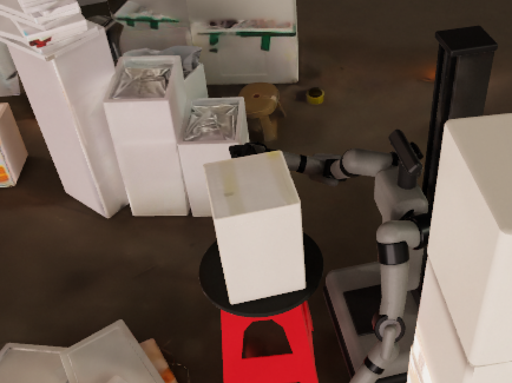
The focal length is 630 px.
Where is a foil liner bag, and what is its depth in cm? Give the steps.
Position in the image: (138, 77)
Edges: (115, 83), (168, 83)
Apparent size = 168 − 115 = 53 px
True size ≈ 21.3 cm
Distance = focal length × true size ÷ apparent size = 630 × 21.3 ÷ 53 = 253.2 cm
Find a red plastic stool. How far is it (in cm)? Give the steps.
Position in the image: (280, 371)
Edges: (223, 358), (313, 349)
Apparent size = √((313 − 223)² + (358 − 349)²) = 90 px
True size ≈ 29.5 cm
Distance = focal length × true size ÷ apparent size = 630 × 29.5 ÷ 90 = 206.5 cm
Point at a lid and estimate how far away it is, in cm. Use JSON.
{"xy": [27, 368], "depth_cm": 226.6}
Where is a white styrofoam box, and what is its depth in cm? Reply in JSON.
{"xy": [162, 120], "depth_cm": 254.0}
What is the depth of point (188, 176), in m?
2.732
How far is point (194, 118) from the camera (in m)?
2.761
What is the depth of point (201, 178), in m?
2.743
